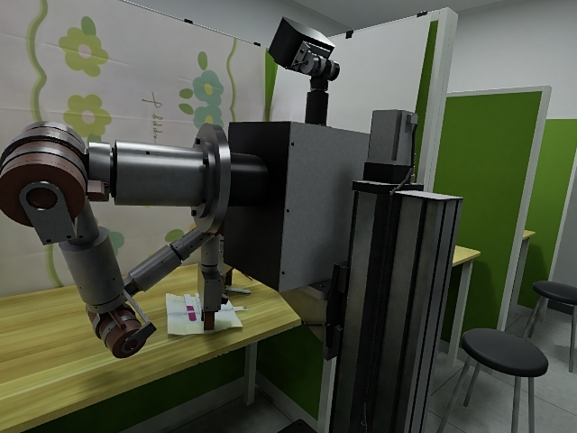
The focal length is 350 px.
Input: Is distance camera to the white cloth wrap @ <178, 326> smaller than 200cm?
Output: Yes
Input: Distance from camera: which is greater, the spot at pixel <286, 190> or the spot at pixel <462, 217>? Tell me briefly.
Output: The spot at pixel <462, 217>.
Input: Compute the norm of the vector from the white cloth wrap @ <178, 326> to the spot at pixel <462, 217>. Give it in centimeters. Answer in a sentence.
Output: I'd say 184.9cm.
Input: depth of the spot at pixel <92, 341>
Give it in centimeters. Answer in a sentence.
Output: The depth is 85.9cm.
